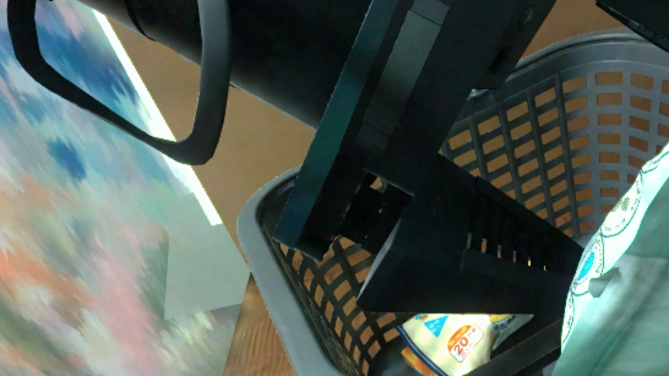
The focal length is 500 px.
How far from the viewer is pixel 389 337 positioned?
626mm

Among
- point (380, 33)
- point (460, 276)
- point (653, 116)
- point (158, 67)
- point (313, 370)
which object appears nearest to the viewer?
point (380, 33)

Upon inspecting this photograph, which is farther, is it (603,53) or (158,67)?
(158,67)

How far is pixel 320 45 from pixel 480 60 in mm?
34

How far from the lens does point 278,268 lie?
1.125 ft

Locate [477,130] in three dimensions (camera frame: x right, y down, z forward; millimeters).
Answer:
(147, -59, 507)

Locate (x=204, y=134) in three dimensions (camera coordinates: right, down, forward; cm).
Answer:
(-2.6, -1.1, 10.0)

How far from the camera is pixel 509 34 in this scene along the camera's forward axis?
7.02 inches

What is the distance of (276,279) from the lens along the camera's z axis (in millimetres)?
333

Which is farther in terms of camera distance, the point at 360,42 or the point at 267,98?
the point at 267,98

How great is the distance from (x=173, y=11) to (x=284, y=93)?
2.9 centimetres

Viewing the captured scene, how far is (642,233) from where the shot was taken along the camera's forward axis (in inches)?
3.00

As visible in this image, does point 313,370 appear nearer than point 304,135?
Yes

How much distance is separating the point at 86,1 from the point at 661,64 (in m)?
0.498

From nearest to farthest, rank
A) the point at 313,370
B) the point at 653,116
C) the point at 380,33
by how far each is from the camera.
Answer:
1. the point at 380,33
2. the point at 313,370
3. the point at 653,116

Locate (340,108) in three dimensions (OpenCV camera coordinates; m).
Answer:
(0.001, -0.017, 0.106)

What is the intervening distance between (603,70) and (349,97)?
50.4 cm

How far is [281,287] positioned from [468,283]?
8.68 inches

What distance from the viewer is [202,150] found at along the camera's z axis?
4.11 inches

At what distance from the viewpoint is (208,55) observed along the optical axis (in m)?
0.086

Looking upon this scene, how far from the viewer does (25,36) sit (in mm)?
136

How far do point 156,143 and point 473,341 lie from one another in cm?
41.2

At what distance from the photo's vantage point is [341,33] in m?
0.104
